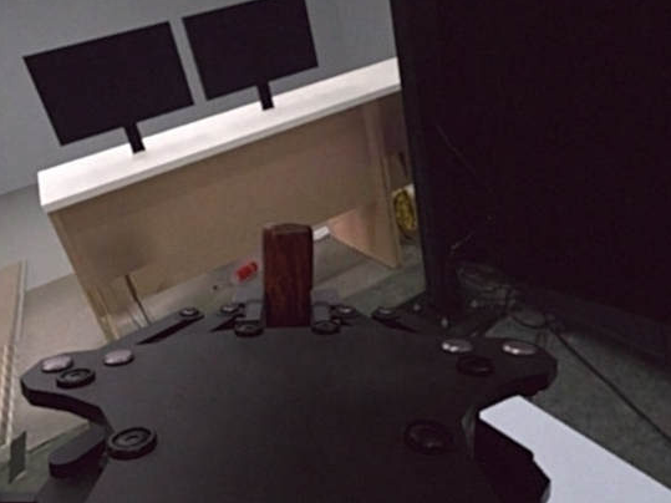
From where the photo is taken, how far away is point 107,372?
0.081 metres

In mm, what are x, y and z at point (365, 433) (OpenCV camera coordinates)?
(3, 23, 63)

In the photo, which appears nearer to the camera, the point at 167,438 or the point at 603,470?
the point at 167,438

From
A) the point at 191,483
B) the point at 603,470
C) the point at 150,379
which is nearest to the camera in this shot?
the point at 191,483

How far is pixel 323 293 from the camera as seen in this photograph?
147 mm

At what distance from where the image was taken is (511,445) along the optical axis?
0.098 metres

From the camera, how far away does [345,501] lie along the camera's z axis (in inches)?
2.00

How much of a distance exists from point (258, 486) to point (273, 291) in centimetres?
9.5

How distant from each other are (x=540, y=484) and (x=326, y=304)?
64mm

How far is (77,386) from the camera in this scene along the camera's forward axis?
75 millimetres

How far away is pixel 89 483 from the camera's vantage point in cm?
8.6

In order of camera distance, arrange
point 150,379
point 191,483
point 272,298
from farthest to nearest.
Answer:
point 272,298 > point 150,379 > point 191,483

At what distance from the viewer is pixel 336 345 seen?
9.3 cm

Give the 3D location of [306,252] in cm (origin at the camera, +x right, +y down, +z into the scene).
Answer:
(-0.9, 0.2, 14.7)

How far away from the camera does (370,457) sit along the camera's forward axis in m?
0.058

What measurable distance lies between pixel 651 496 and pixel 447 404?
1.520ft

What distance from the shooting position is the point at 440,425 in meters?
0.063

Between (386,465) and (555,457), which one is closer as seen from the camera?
(386,465)

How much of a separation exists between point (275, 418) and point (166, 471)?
0.053 ft

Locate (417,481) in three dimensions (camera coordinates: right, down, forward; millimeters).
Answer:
(8, 25, 54)

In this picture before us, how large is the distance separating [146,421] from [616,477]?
0.493 meters

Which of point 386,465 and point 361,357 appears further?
point 361,357
